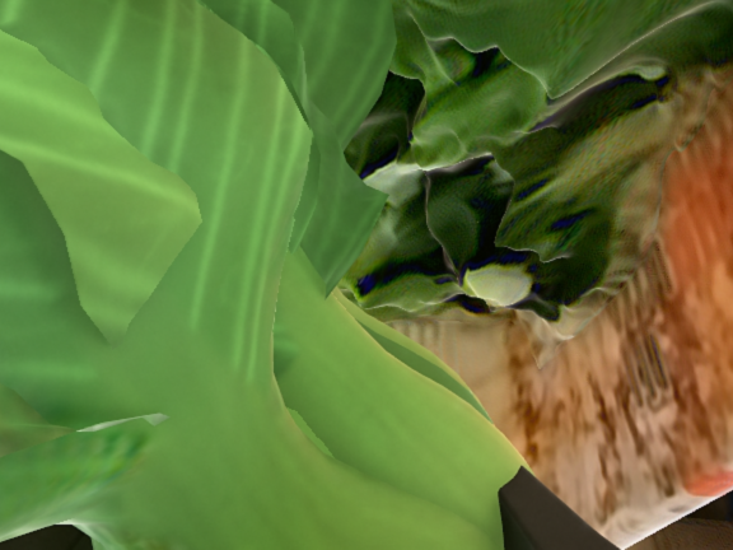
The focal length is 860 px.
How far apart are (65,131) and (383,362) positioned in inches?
1.94

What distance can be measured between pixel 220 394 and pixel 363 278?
48.9cm

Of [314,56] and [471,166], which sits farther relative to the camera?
[471,166]

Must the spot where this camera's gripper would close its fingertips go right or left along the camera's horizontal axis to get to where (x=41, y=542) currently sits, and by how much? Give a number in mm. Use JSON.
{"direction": "left", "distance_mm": 22}

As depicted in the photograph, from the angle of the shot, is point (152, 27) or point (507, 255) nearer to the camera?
point (152, 27)

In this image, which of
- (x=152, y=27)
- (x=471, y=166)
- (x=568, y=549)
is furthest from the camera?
(x=471, y=166)

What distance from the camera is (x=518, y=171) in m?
0.487

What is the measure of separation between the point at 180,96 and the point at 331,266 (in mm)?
34

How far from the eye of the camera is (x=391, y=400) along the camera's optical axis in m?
0.089

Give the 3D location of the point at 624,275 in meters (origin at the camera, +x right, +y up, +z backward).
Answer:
(0.151, 0.000, -0.514)

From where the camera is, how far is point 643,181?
1.661 ft

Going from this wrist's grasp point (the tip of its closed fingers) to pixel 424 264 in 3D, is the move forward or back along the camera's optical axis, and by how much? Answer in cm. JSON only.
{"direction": "forward", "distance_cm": 44.0}

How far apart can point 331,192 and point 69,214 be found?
1.69 inches

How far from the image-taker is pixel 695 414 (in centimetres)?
44.4

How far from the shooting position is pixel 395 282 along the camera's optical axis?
549 mm

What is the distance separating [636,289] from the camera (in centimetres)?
50.6

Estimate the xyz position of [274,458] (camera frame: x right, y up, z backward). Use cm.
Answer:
(-0.8, -1.6, -7.3)

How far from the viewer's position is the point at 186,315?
0.062 metres

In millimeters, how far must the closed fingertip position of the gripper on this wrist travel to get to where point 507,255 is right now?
414

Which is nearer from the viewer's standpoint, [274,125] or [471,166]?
[274,125]

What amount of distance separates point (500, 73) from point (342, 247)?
348mm

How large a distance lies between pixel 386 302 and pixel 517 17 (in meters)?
0.222

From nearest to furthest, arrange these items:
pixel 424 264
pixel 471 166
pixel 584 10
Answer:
1. pixel 584 10
2. pixel 471 166
3. pixel 424 264

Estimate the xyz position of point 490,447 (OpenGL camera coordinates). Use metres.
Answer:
(0.014, -0.019, -0.097)

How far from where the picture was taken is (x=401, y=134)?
1.645ft

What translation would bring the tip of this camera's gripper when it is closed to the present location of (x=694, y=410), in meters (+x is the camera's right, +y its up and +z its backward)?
(0.174, -0.043, -0.329)

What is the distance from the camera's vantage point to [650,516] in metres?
0.464
